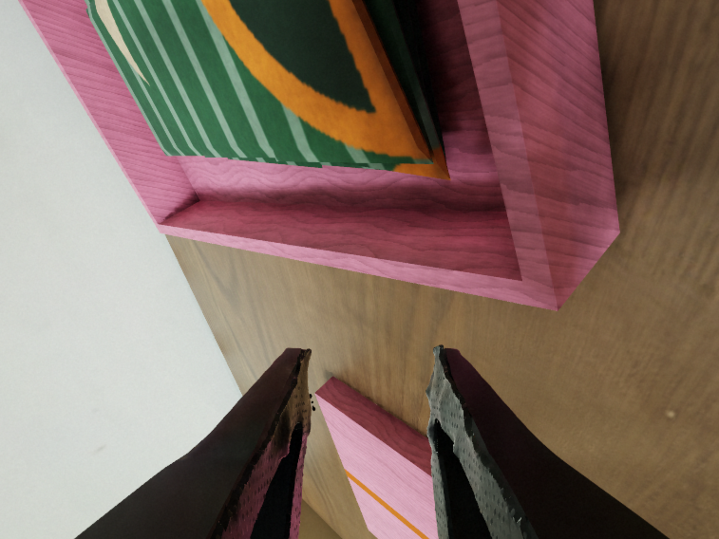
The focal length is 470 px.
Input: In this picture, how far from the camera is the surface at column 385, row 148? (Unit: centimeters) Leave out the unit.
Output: 14.2
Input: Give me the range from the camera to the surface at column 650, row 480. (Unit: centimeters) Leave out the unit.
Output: 18.7
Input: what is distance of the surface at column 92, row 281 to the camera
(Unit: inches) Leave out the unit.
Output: 17.5
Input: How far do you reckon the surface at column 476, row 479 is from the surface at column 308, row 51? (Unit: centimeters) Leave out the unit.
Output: 12.5
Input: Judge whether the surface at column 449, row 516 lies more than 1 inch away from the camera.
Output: Yes.
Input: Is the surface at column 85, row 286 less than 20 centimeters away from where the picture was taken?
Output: No.
